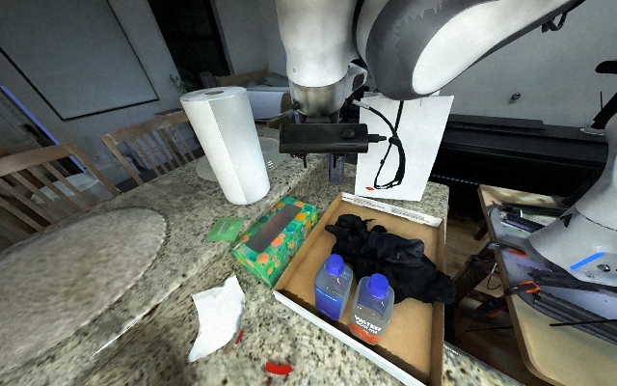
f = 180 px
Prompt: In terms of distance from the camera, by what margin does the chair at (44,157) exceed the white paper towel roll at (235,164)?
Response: About 0.345 m.

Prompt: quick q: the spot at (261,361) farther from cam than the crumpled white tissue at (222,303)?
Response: No.

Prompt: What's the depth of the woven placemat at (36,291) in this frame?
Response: About 0.365 m.

